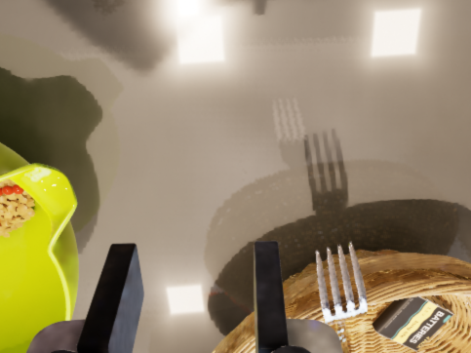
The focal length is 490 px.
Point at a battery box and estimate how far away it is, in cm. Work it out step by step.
Pixel: (410, 316)
Endpoints: (391, 340), (433, 297)
Apparent size = √((433 - 391)² + (340 - 297)²) = 60 px
True size ≈ 4.5 cm
Depth = focal length × true size / apparent size = 490 × 4.5 / 60 = 36.8 cm
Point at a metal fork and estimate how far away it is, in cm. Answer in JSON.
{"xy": [338, 321], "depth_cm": 27.6}
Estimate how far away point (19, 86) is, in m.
0.29
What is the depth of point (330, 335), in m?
0.11
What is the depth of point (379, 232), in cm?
36.9
